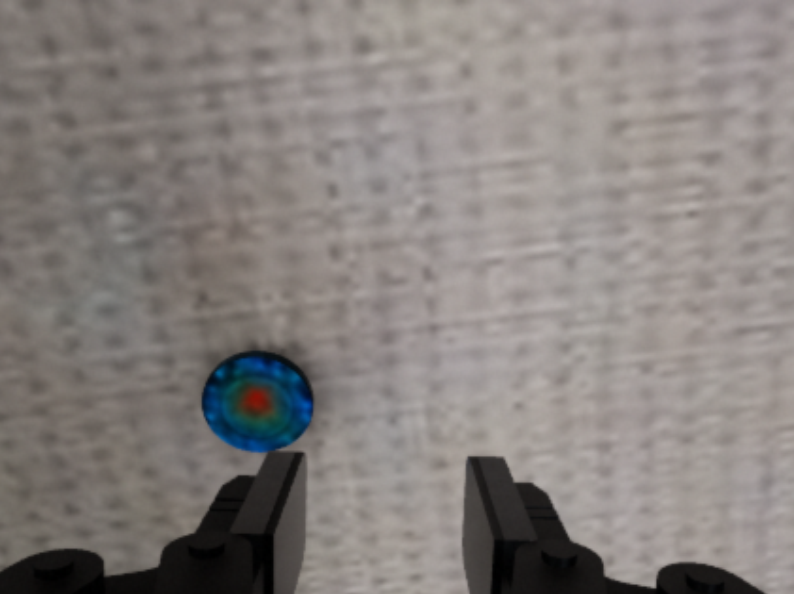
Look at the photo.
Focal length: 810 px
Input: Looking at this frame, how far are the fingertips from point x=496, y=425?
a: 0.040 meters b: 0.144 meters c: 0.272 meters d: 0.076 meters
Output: d
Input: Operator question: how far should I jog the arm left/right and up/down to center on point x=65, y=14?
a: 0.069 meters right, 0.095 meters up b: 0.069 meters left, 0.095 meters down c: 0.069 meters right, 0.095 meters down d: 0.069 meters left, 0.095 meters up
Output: d
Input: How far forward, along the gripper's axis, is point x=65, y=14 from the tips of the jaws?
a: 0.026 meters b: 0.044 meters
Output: b
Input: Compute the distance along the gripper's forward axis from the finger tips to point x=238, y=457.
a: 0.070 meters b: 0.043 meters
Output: a
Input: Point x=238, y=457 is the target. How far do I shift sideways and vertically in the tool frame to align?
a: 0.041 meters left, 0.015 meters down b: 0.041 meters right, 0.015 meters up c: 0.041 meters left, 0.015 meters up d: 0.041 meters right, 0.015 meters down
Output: a
